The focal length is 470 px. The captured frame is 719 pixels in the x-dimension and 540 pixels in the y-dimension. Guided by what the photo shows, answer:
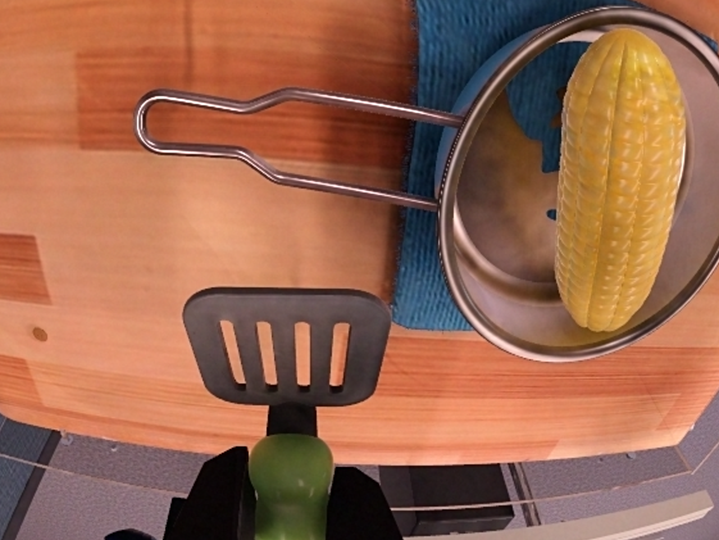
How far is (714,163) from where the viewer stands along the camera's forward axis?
0.111 m

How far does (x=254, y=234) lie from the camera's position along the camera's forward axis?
0.137 m

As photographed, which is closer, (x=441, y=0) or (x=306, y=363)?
(x=441, y=0)

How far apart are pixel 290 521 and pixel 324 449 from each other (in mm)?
19

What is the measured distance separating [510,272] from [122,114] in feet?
0.415

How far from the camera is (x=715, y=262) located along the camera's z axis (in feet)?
0.378

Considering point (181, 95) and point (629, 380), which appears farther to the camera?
point (629, 380)

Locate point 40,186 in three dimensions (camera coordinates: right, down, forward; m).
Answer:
(-0.100, -0.027, 0.121)

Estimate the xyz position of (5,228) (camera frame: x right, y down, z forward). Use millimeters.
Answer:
(-121, -15, 127)

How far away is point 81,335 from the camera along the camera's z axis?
0.153 m

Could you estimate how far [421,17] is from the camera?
10.3cm

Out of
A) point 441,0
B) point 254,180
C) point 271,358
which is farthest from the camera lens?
point 271,358

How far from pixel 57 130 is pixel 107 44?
31mm

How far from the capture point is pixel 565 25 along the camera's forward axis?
80 millimetres

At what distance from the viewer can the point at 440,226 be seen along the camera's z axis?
103 millimetres

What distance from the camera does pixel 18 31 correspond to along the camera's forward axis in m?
0.095

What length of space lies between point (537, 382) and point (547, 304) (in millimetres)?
52
